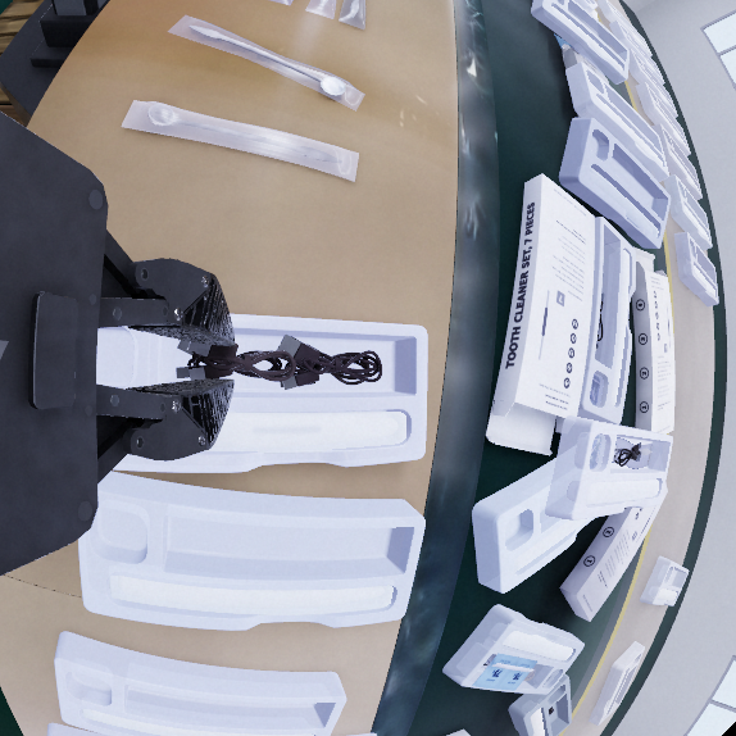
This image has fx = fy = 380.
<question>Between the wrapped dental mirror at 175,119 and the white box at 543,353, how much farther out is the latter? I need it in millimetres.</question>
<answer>119 millimeters</answer>
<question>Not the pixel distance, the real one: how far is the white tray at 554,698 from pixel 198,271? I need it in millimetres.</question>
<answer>709 millimeters</answer>
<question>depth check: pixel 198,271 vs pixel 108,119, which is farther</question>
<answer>Pixel 108,119</answer>
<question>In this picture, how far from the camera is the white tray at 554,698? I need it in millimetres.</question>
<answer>382 millimeters</answer>
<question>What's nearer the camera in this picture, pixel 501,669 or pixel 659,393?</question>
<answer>Pixel 501,669</answer>
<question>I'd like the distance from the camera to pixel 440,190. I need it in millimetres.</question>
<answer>305 millimeters</answer>
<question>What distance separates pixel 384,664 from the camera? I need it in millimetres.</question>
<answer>286 millimeters</answer>
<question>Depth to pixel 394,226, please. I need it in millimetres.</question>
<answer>285 millimeters</answer>
